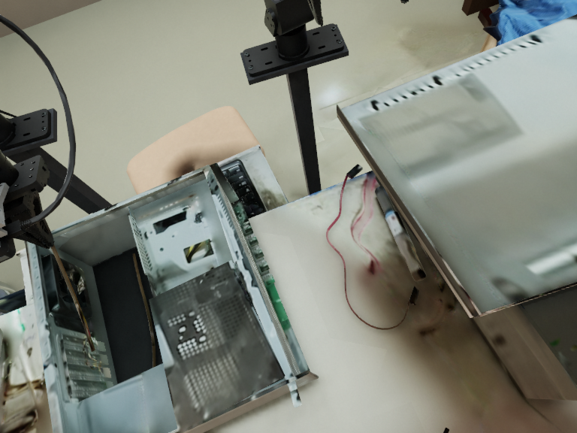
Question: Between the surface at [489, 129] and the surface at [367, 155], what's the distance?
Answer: 15.7 cm

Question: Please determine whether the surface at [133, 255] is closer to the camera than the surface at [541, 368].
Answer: No

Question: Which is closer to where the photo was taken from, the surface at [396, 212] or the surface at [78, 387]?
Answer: The surface at [78, 387]

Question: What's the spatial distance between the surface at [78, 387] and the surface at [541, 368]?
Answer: 55.4 cm

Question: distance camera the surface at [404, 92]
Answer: 54.4 cm

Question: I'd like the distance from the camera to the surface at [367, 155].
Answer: 50.3 cm

